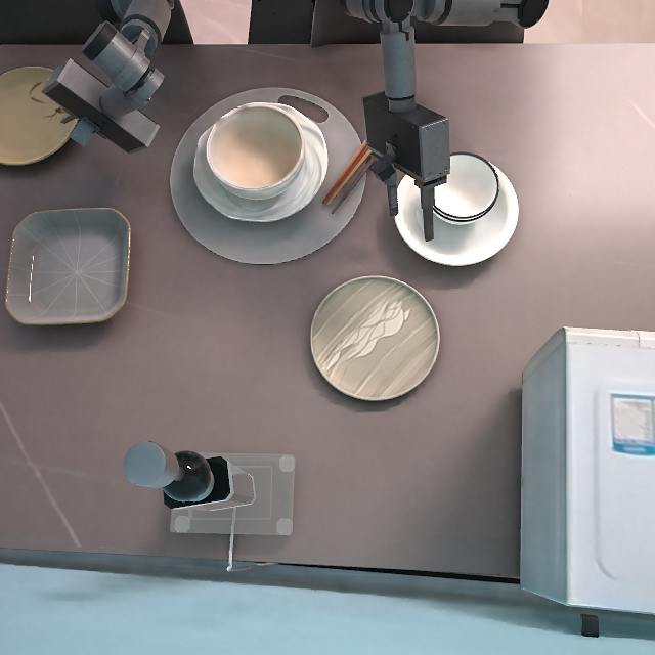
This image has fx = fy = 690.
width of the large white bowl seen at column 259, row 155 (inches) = 6.3
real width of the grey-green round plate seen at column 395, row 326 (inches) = 8.0
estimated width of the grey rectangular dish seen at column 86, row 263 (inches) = 7.8
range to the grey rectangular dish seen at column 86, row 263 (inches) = 45.8
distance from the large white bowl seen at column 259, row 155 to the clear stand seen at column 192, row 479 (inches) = 25.3
